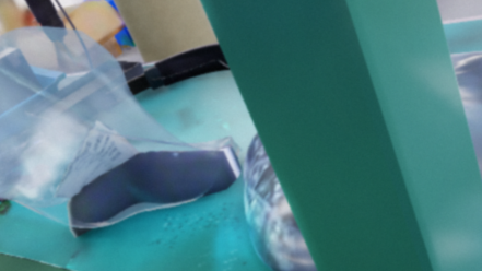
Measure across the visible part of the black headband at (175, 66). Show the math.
Actual size ~ 3.4 cm
Endpoints: (172, 55), (179, 81)
Apparent size = sqrt((179 - 172)**2 + (81 - 55)**2) = 27 px
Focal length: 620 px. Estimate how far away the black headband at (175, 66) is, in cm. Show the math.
Distance from the camera = focal length * actual size / apparent size = 620 * 3.4 / 27 = 78.1 cm
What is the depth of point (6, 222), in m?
0.631
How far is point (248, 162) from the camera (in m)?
0.476
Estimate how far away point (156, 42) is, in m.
1.191
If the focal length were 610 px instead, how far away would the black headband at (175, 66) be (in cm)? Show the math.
Distance from the camera = focal length * actual size / apparent size = 610 * 3.4 / 27 = 76.8 cm
